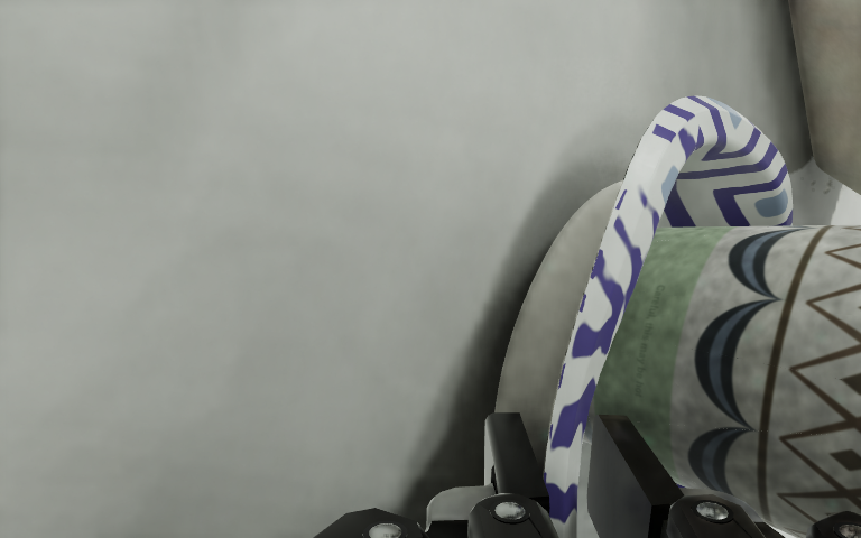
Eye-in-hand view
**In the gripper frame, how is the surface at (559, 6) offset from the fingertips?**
Right: 0.6 centimeters, up: 9.1 centimeters, forward: 3.9 centimeters.

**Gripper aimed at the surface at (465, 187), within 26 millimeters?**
Nope.

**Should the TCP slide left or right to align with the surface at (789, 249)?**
Right.

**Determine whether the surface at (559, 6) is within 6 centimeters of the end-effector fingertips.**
Nope.

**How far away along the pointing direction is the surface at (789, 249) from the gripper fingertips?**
Roughly 1.1 centimeters.

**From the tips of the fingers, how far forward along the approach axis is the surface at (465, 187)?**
Roughly 1.2 centimeters.

